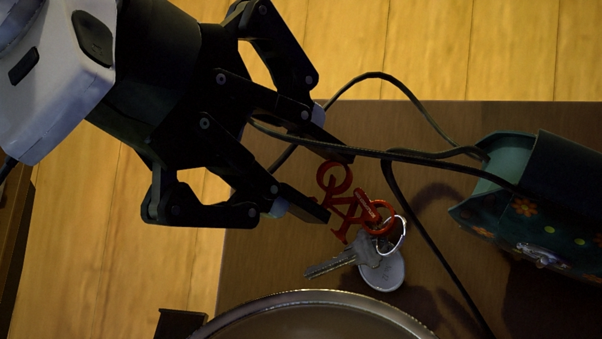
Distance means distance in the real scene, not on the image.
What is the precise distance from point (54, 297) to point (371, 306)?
72.55 inches

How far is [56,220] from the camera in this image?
2677 mm

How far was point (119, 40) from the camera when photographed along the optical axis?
802mm

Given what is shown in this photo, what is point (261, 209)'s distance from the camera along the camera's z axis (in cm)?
88.4

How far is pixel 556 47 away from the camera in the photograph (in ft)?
8.400

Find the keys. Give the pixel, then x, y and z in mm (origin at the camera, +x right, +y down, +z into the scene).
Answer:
(376, 266), at (42, 53, 902)

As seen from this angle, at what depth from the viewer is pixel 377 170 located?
0.951 metres

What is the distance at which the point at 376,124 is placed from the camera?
0.961 meters

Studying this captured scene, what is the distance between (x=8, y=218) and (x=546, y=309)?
37.06 inches

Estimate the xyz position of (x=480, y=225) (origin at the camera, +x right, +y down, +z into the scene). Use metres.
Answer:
(0.094, 0.030, 0.863)

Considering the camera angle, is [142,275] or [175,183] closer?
[175,183]

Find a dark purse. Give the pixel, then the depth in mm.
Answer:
[536,195], 813 mm

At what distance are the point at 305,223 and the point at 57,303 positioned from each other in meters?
1.728

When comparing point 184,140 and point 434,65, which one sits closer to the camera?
point 184,140

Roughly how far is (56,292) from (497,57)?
2.610 feet

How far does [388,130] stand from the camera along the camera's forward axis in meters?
0.958

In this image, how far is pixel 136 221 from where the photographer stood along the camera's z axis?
2.640 m

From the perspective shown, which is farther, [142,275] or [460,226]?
[142,275]

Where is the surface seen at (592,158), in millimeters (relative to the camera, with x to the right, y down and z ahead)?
(144, -6, 812)
